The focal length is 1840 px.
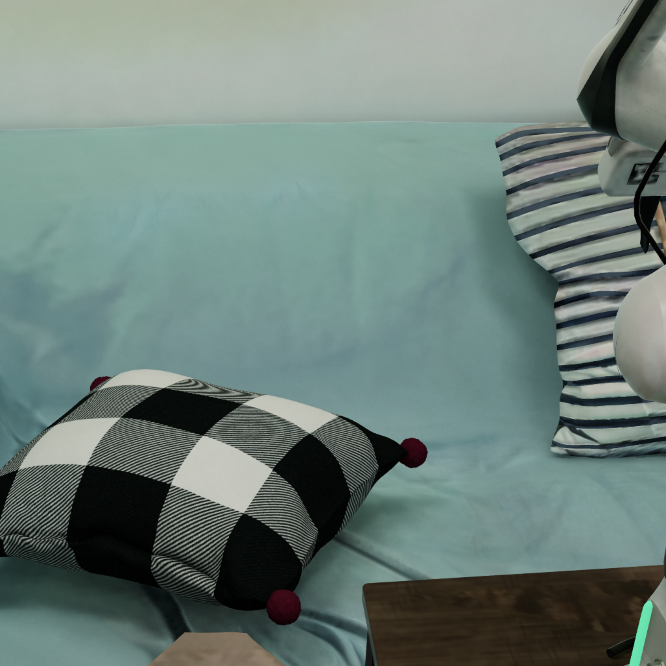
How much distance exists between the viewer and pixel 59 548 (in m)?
1.792

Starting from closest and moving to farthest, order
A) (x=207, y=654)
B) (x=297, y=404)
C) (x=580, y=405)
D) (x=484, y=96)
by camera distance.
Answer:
1. (x=207, y=654)
2. (x=297, y=404)
3. (x=580, y=405)
4. (x=484, y=96)

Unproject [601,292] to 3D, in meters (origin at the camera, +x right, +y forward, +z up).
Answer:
(0.320, 2.193, 0.049)

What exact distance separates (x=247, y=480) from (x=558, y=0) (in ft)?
3.333

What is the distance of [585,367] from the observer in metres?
2.184

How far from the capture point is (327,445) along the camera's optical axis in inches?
74.43

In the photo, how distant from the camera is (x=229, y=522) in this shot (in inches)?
68.73

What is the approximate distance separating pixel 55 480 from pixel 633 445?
28.82 inches

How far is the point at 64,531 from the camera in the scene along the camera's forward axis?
5.863 feet

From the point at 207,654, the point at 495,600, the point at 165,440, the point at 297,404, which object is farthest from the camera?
the point at 297,404

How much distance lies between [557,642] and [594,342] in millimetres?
609

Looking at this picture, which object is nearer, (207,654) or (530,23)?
(207,654)

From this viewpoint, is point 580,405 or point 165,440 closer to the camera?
point 165,440

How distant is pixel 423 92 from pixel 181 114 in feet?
1.101

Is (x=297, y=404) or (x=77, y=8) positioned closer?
(x=297, y=404)

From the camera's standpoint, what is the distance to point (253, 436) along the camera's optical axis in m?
1.846

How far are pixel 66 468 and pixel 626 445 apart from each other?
71.3cm

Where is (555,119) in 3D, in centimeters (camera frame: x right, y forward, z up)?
(31.4, 258.9, 30.1)

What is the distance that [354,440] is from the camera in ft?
6.320

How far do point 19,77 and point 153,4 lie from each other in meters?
0.201

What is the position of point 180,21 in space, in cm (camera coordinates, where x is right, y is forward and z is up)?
(-20.1, 242.4, 41.2)

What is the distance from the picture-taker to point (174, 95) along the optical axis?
246.9cm

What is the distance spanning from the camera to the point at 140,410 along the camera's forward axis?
1.871 m
